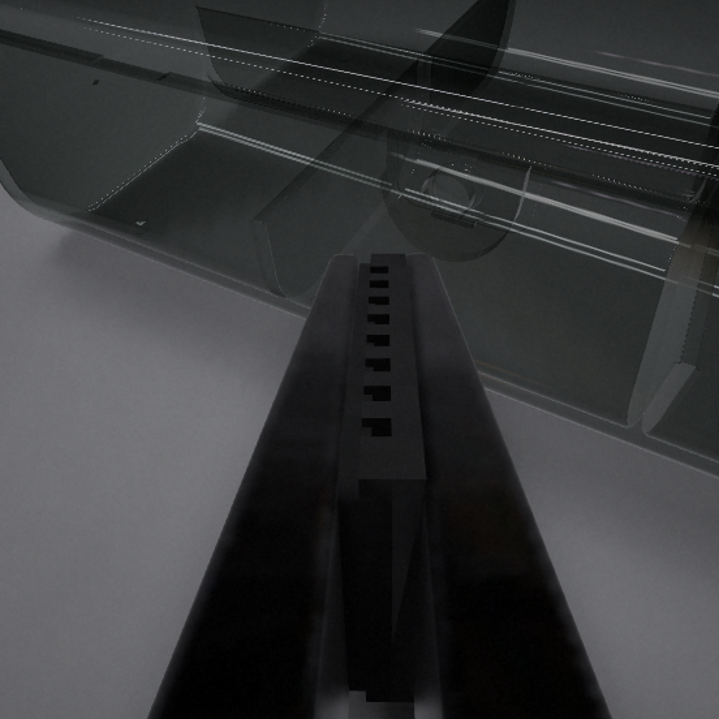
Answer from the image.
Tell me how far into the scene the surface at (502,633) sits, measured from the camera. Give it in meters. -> 0.025
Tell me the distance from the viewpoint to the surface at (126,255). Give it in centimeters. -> 11.8
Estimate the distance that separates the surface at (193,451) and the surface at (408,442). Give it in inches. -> 2.4
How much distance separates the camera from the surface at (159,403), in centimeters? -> 9.4
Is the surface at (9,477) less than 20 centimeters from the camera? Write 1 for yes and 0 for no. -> 1
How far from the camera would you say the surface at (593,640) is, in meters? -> 0.069
